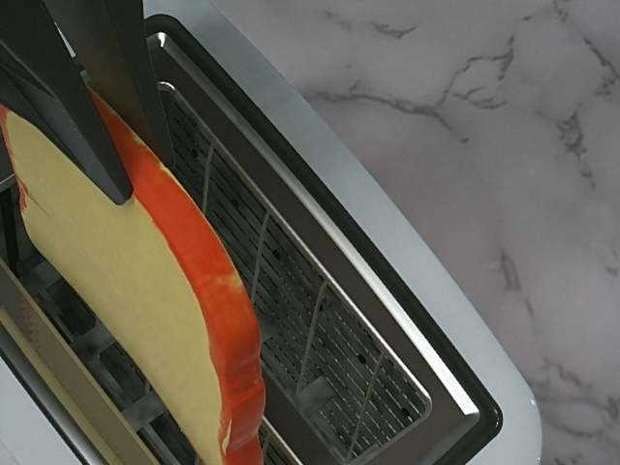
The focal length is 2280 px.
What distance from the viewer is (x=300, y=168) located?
26.95 inches

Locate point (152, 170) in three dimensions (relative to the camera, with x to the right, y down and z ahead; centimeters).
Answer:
(-3.8, -1.5, 54.5)

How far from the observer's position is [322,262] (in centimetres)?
67.4

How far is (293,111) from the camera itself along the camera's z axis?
2.273ft

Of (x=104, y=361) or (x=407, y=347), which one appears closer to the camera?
(x=407, y=347)

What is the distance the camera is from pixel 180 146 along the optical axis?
0.737 meters

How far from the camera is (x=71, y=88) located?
1.698 ft

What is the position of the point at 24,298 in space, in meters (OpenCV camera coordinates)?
(-0.083, 0.019, 0.663)

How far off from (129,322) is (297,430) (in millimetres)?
62

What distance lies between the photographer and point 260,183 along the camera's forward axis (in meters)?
0.683

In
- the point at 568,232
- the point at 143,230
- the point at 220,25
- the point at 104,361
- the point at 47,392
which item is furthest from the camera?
the point at 568,232

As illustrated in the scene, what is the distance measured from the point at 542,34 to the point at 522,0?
0.017 metres

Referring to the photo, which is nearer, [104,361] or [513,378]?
[513,378]

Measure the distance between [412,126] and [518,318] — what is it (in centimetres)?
8.8

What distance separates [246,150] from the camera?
0.687 m

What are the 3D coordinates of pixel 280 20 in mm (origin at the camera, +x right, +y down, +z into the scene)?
(-12, -83, 896)

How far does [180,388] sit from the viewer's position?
24.29 inches

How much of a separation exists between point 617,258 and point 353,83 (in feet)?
0.403

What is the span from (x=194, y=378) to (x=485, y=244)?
292mm

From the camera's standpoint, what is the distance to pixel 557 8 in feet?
2.976

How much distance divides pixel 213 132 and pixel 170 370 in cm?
10.0

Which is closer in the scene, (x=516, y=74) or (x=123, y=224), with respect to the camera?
(x=123, y=224)

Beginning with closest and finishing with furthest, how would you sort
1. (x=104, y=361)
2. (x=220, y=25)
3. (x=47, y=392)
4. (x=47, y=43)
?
(x=47, y=43) → (x=47, y=392) → (x=220, y=25) → (x=104, y=361)
